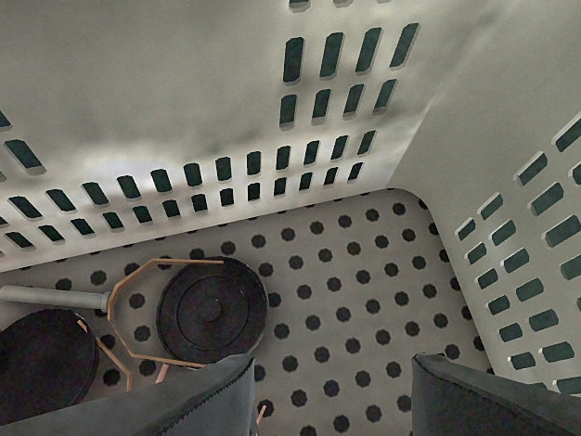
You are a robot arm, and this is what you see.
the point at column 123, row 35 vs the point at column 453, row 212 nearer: The point at column 123, row 35.
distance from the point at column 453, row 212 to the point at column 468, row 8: 14.3 centimeters.
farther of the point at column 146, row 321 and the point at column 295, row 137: The point at column 146, row 321.
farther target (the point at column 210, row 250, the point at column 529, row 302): The point at column 210, row 250.
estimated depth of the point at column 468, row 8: 19.2 centimeters.
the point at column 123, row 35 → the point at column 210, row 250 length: 17.1 centimeters.
